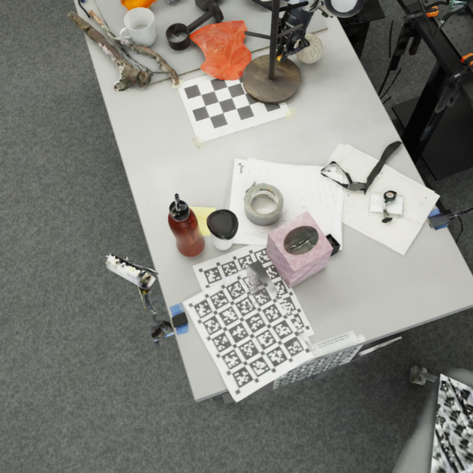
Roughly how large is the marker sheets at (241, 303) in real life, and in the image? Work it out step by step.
Physical size ≈ 33.6 cm
Opposite edges: (217, 257), (280, 376)
Size in the image = √((280 − 217)² + (376 − 257)²) = 135 px
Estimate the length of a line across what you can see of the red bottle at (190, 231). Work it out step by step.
Physical size ≈ 6.2 cm
Opposite edges: (175, 237), (199, 228)
Size in the image = √((199 − 175)² + (237 − 228)²) = 26 px
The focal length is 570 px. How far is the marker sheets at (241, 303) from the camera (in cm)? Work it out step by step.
Distance = focal length × physical size / size in the image = 570 × 33.6 / 135 = 141.9 cm
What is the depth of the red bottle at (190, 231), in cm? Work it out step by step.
Distance = focal length × physical size / size in the image = 570 × 6.2 / 26 = 135.9 cm
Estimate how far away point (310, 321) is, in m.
1.387
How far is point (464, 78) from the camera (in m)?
1.583
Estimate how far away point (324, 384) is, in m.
2.052
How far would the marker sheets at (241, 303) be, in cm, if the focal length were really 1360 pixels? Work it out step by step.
Distance = focal length × physical size / size in the image = 1360 × 33.6 / 135 = 338.5 cm
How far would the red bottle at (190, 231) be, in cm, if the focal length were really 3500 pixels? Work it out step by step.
Distance = focal length × physical size / size in the image = 3500 × 6.2 / 26 = 834.6 cm
